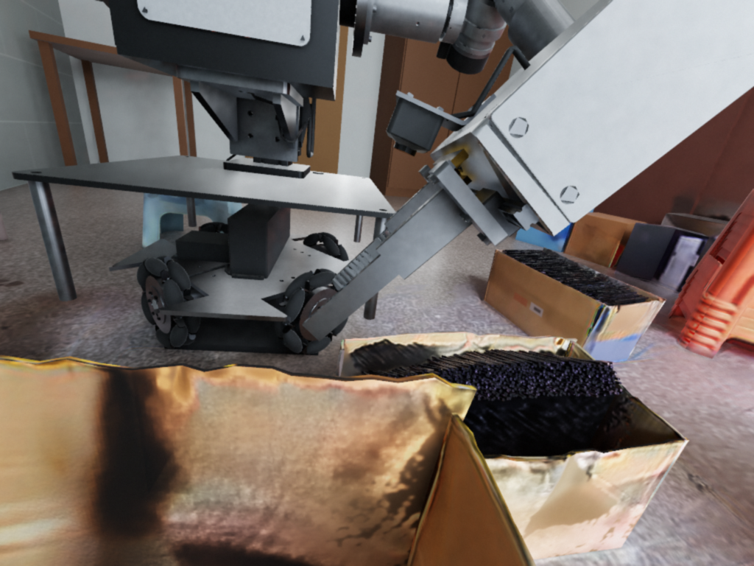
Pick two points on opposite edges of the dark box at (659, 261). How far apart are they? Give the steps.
Physical span ≈ 25.7 cm
Edges: (654, 282), (670, 225)
Span in pixels = √((670 − 654)² + (282 − 225)²) = 59 px
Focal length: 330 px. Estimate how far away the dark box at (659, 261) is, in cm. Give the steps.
Distance from the camera = focal length × physical span / span in pixels = 330 × 25.7 / 59 = 143.7 cm
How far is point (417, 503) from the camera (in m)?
0.201
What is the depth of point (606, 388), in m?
0.389
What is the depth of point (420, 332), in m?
0.828
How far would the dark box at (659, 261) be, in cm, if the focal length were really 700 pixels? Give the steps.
Distance from the camera = focal length × physical span / span in pixels = 700 × 25.7 / 59 = 304.9 cm
